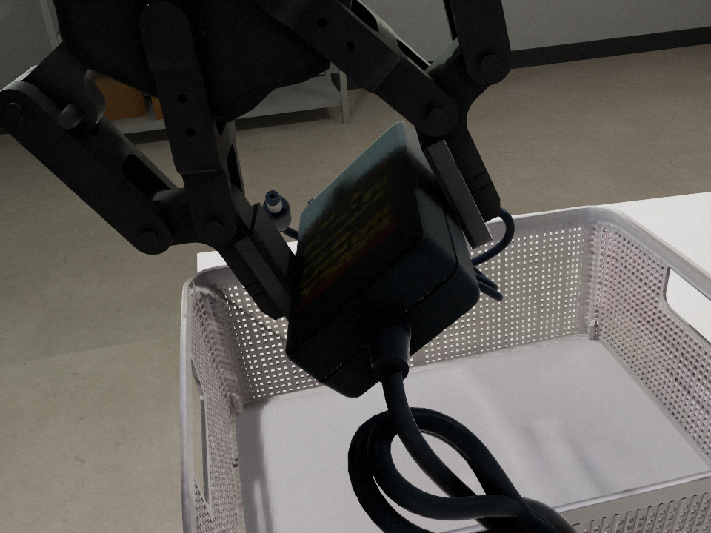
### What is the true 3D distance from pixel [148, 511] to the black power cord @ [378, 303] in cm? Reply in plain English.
148.5 centimeters

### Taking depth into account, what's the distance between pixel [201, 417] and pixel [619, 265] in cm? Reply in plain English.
Roughly 35.3 centimeters in a straight line.

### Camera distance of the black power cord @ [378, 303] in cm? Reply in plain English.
Looks like 18.6 centimeters.

